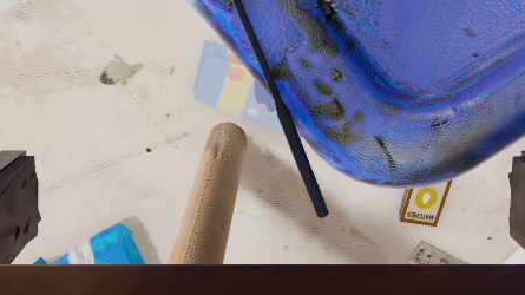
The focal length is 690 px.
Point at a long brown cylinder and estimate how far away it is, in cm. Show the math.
Location: (223, 157)
Opposite edges: (191, 190), (234, 204)
Apparent size = √((234 - 191)² + (204 - 190)²) = 45 px
True size ≈ 3.5 cm
Distance = focal length × true size / apparent size = 690 × 3.5 / 45 = 53.7 cm
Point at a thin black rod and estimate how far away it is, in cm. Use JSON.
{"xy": [309, 181], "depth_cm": 26.8}
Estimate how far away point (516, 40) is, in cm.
25.9
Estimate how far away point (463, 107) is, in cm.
26.1
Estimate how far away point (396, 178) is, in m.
0.272
